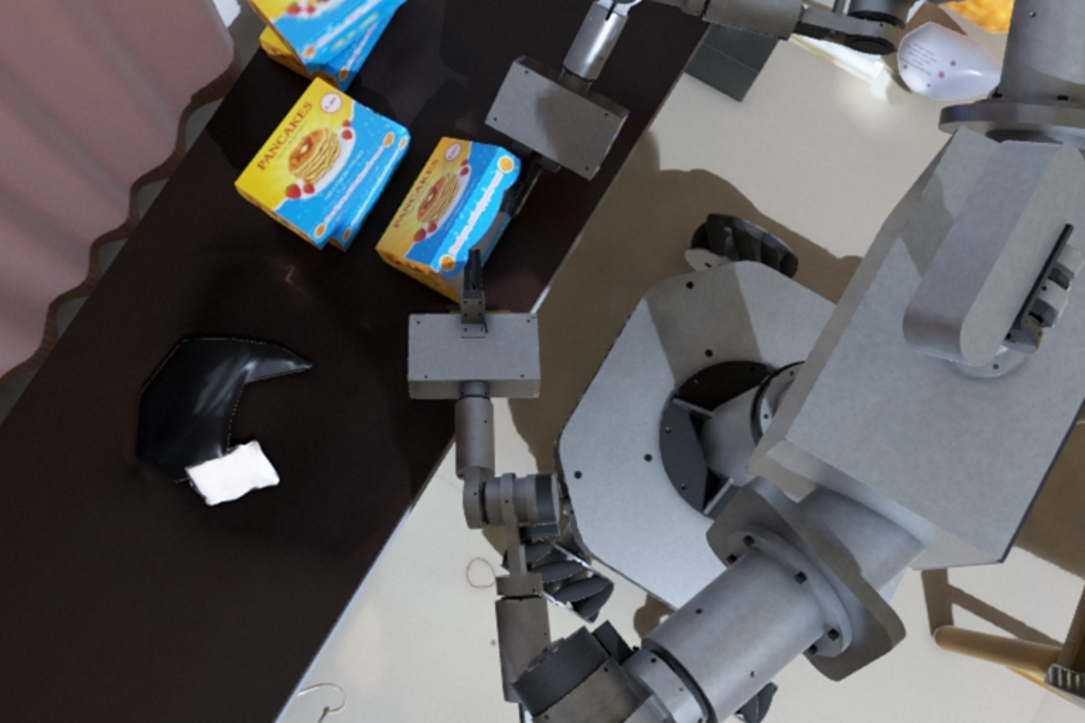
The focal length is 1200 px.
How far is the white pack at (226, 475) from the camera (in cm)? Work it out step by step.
Physical size ≈ 9.5 cm
Edges: (194, 487), (267, 461)
Size in pixels = √((267 - 194)² + (487 - 461)²) = 77 px
Distance = focal length × physical size / size in pixels = 1200 × 9.5 / 77 = 148.1 cm
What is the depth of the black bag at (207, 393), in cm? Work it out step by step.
Physical size ≈ 20.5 cm
Edges: (140, 461), (259, 342)
Size in pixels = √((259 - 140)² + (461 - 342)²) = 168 px
Distance = focal length × physical size / size in pixels = 1200 × 20.5 / 168 = 146.4 cm
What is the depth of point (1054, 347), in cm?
88.6
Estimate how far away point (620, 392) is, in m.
1.84
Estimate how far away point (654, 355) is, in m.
1.85
